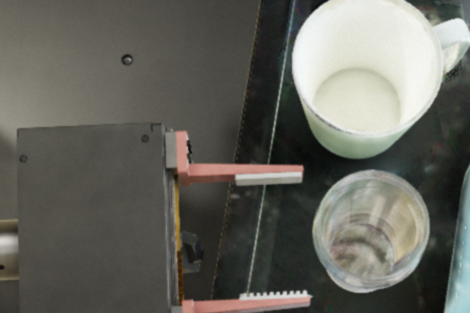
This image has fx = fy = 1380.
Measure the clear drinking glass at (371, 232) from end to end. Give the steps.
Physical size ≈ 7.1 cm
Opposite edges: (352, 173), (390, 286)
Size in pixels = sqrt((390 - 352)^2 + (286 - 173)^2) = 119 px
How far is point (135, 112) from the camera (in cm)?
154.5
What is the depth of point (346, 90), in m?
0.95
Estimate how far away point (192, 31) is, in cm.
156.2
